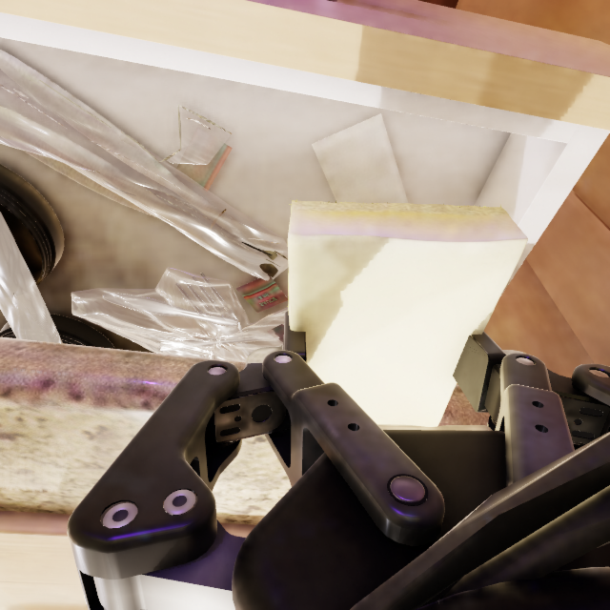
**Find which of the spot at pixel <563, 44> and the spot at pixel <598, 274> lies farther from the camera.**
the spot at pixel <598, 274>

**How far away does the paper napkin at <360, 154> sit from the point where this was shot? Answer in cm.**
25 centimetres

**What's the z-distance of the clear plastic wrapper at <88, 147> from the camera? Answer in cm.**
24 centimetres

